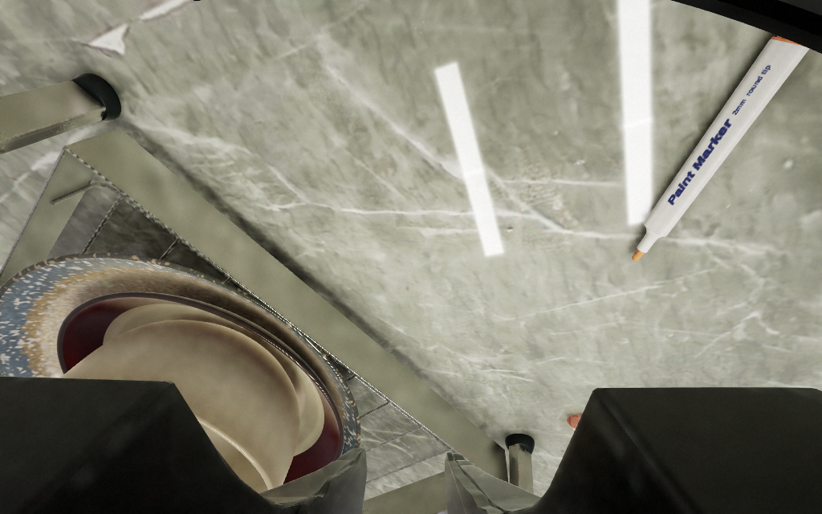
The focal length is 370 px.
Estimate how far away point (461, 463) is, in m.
0.113
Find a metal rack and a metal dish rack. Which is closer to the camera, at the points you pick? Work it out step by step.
Metal rack: pixel (354, 349), depth ≈ 24.7 cm
Metal dish rack: pixel (65, 109), depth ≈ 18.6 cm
Comparison: 18.6 < 24.7
Answer: metal dish rack
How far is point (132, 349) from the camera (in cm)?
19.6
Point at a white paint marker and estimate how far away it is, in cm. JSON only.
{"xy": [706, 154], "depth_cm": 16.5}
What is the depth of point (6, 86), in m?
0.216
